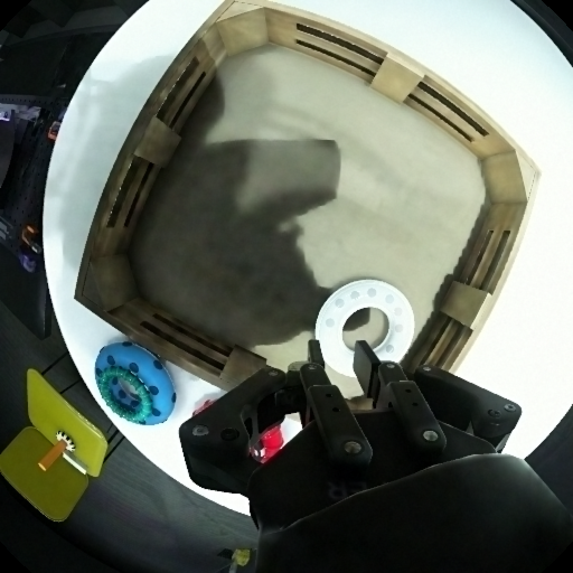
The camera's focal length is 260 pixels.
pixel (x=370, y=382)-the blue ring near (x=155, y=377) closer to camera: pixel (x=370, y=382)
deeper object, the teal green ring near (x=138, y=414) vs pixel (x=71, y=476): pixel (x=71, y=476)
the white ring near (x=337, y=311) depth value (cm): 19.3
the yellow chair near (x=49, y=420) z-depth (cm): 68.5
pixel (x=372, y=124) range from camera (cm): 18.4
